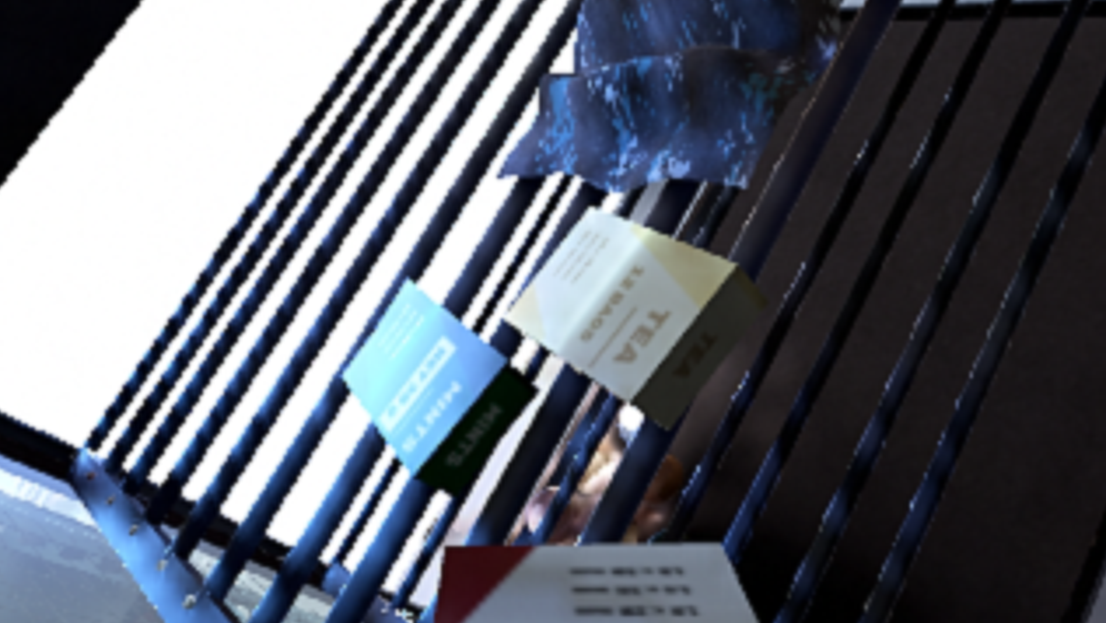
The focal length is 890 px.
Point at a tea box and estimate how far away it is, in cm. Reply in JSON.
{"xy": [638, 327], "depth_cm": 29.5}
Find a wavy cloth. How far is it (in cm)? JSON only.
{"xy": [740, 12], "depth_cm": 35.5}
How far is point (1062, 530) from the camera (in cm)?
66.7
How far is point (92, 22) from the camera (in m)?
0.128
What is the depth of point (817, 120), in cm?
32.7
